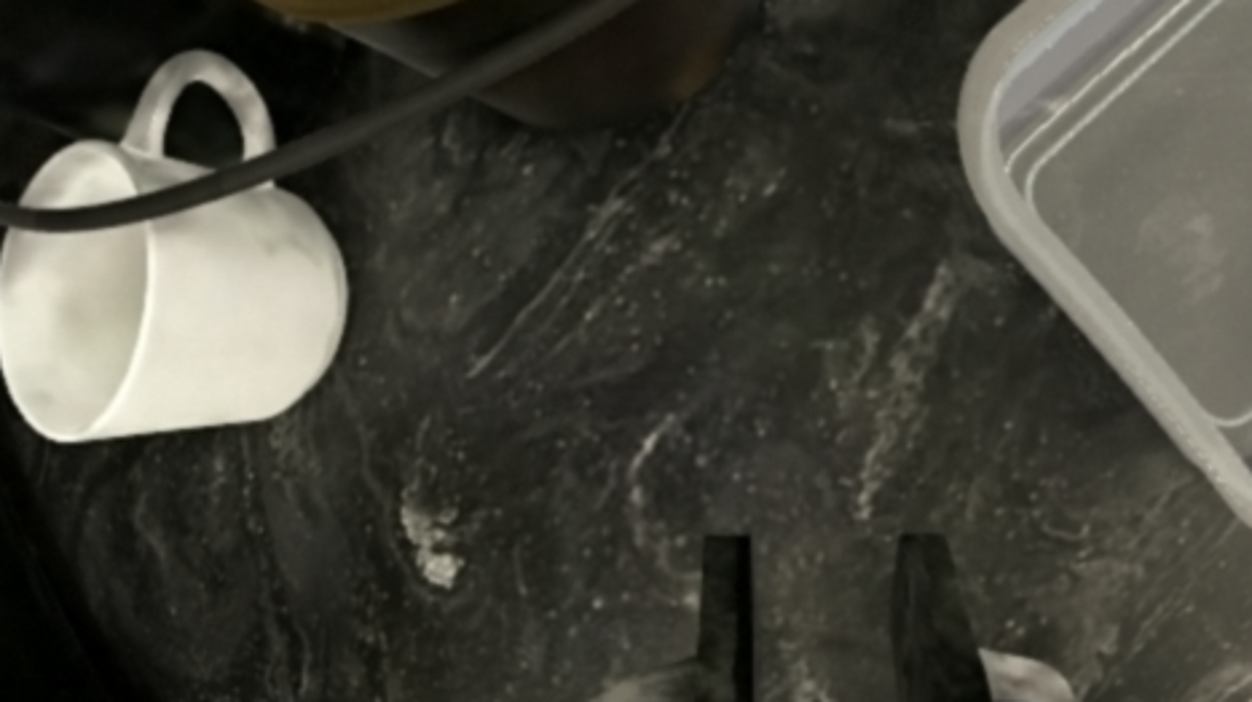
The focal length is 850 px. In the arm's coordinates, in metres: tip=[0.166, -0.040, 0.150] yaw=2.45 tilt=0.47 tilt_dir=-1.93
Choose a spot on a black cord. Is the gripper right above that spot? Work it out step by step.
Black cord: at (269, 162)
Where the gripper would land: (849, 500)
Error right in the image ≈ -0.108 m
Error up in the image ≈ 0.079 m
Image right, in the arm's axes = (cos(yaw), sin(yaw)) = (cos(2.45), sin(2.45)) = (-0.770, 0.638)
Image up, in the arm's axes = (-sin(yaw), cos(yaw)) = (-0.638, -0.770)
Move = error right * image right + error up * image up = -0.108 * (-0.770, 0.638) + 0.079 * (-0.638, -0.770) = (0.033, -0.130) m
Target = tip + move = (0.166, -0.040) + (0.033, -0.130) = (0.199, -0.170) m
Length of the move = sqrt(0.033^2 + (-0.130)^2) = 0.134 m
Lined up (within 0.02 m)? 0.134 >= 0.02, so no
